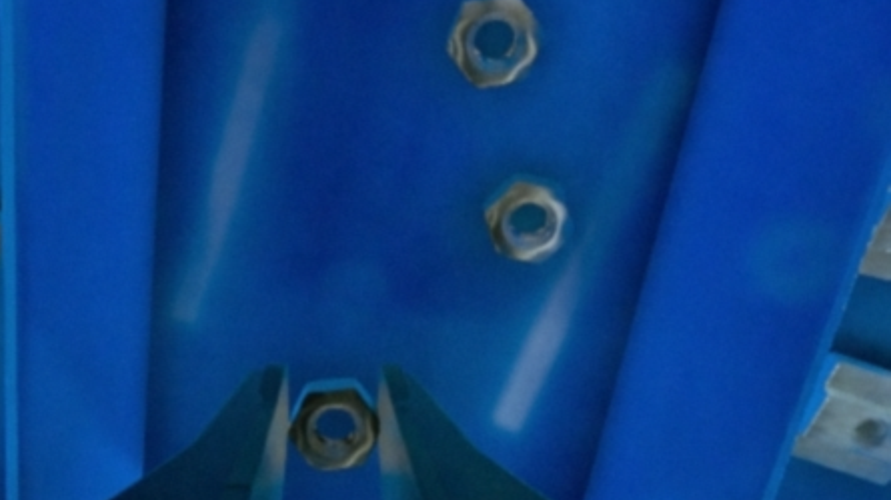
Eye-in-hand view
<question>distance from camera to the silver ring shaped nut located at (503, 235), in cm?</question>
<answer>Measured from the camera, the silver ring shaped nut located at (503, 235) is 15.2cm away.</answer>
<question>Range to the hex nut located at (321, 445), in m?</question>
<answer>The depth of the hex nut located at (321, 445) is 0.146m.</answer>
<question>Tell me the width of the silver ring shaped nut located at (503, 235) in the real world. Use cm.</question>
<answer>The physical width of the silver ring shaped nut located at (503, 235) comes out to 1.3cm.</answer>
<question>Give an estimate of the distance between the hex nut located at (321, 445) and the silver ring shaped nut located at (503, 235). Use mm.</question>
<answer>The real-world distance between the hex nut located at (321, 445) and the silver ring shaped nut located at (503, 235) is approximately 42mm.</answer>
